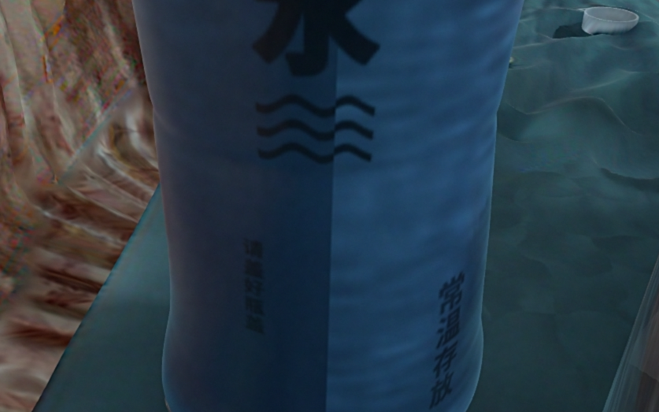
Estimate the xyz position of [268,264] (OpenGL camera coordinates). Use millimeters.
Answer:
(-12, -11, -133)

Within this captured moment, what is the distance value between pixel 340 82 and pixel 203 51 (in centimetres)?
2.4

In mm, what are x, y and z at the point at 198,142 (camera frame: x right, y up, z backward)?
(-24, 12, -128)

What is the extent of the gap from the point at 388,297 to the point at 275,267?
23 mm

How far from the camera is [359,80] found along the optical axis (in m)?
0.113

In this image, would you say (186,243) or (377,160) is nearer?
(377,160)

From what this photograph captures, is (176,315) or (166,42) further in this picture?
(176,315)

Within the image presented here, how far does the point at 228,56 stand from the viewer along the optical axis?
0.370 feet

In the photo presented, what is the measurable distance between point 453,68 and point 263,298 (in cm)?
5.8

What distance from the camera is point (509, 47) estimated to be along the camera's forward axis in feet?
0.434

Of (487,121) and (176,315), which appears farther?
(176,315)

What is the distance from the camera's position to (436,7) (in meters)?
0.110

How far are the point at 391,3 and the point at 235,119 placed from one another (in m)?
0.033

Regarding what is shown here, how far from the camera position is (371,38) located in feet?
0.357

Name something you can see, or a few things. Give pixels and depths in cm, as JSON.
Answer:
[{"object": "white round bottle cap", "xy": [608, 17], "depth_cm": 55.5}]

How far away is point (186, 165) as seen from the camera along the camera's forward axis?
0.435ft

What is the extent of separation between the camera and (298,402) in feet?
0.488

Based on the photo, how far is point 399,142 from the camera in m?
0.122
